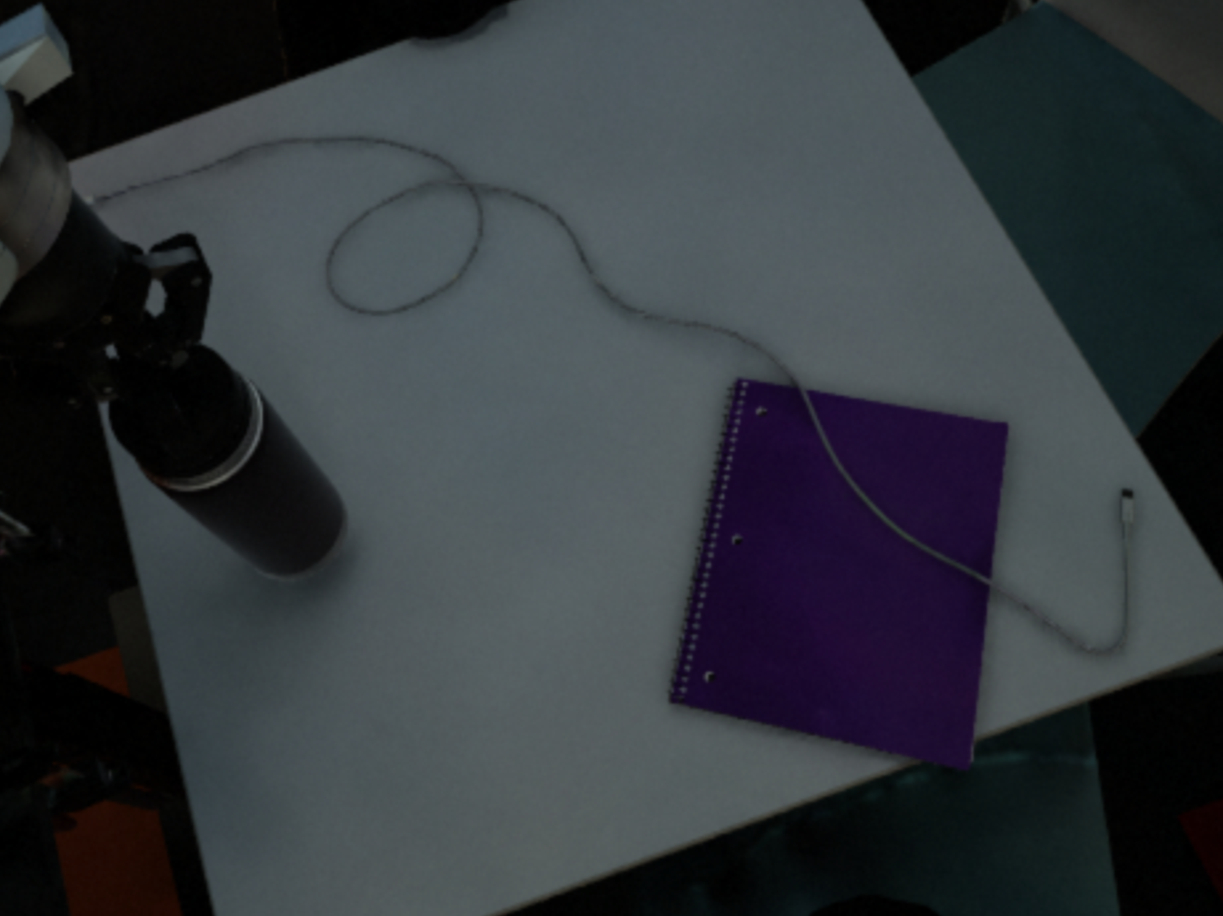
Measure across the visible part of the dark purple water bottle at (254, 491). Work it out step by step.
Actual span ≈ 8.4 cm
Edge pixels: (209, 533), (304, 446)
Span in pixels = sqrt((304 - 209)^2 + (533 - 446)^2) = 129 px
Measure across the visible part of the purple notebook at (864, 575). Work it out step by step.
Actual span ≈ 20.6 cm
Edge pixels: (700, 542), (988, 600)
Span in pixels = sqrt((988 - 700)^2 + (600 - 542)^2) = 294 px
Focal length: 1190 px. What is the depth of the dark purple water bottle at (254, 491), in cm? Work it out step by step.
Depth = focal length * actual span / span in pixels = 1190 * 8.4 / 129 = 77.5 cm
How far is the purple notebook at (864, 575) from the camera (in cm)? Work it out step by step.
Depth = focal length * actual span / span in pixels = 1190 * 20.6 / 294 = 83.4 cm
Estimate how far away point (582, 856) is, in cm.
83.5
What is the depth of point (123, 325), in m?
0.58
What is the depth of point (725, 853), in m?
1.07
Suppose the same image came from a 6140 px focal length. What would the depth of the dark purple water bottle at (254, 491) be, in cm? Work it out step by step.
Depth = focal length * actual span / span in pixels = 6140 * 8.4 / 129 = 399.8 cm
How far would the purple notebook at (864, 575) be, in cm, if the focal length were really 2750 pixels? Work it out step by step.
Depth = focal length * actual span / span in pixels = 2750 * 20.6 / 294 = 192.7 cm
